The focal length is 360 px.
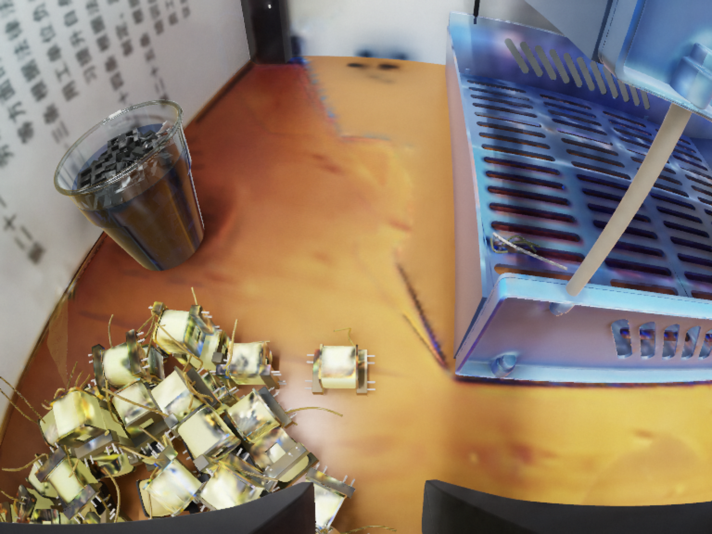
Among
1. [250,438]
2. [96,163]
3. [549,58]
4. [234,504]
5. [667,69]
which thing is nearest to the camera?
[667,69]

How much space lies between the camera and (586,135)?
225 millimetres

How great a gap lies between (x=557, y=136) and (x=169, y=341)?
0.261 meters

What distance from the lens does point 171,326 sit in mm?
113

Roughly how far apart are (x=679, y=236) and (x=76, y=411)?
0.308 metres

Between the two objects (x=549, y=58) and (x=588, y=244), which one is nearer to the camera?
(x=588, y=244)

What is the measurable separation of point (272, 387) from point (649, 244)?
213 mm

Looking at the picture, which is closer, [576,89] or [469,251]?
[469,251]

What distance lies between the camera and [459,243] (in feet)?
0.490

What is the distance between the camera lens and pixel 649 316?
9.0 centimetres

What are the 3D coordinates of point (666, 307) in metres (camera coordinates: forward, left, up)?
(0.080, -0.092, -0.012)

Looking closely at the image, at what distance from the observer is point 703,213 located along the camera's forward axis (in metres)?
0.182

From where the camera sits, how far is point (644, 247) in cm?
16.4

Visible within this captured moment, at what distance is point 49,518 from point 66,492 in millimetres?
14

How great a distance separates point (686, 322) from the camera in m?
0.089

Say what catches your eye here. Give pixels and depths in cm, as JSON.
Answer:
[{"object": "clear plastic cup", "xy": [170, 237], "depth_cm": 14.5}, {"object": "heaped yellow coil", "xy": [70, 490], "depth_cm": 7.6}]

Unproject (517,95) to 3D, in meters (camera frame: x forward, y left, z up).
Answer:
(0.251, -0.131, 0.138)

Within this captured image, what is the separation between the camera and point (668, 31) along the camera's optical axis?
0.032 metres
